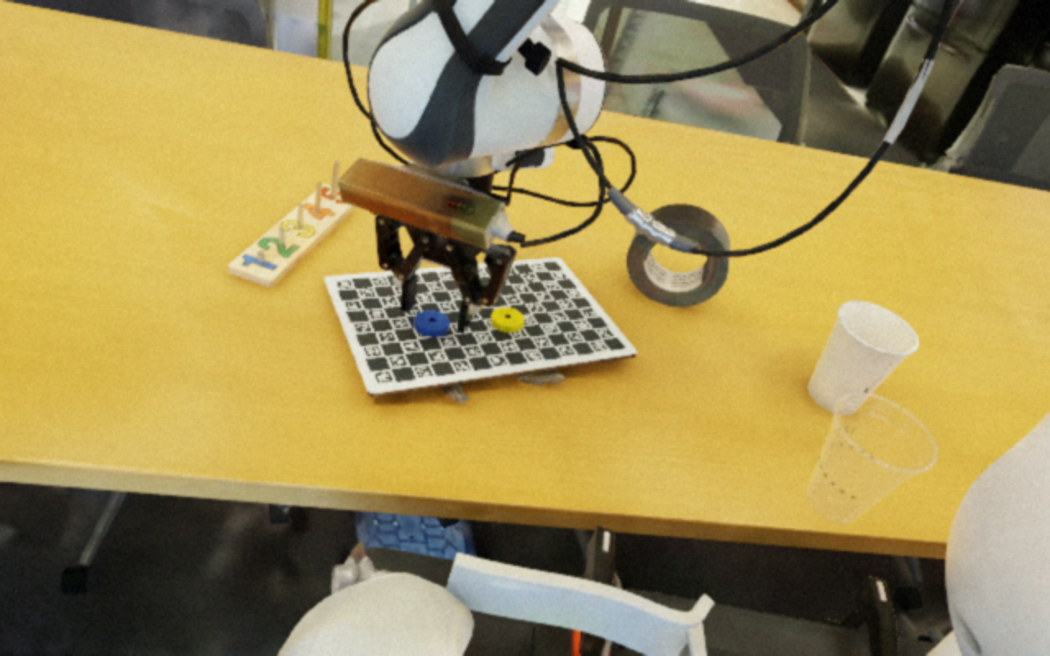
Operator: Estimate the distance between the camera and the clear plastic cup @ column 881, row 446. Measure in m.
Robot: Around 0.723 m.
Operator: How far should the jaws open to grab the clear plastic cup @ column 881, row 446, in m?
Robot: Around 0.119 m.
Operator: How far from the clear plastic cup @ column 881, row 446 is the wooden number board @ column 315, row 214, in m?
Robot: Around 0.685 m.
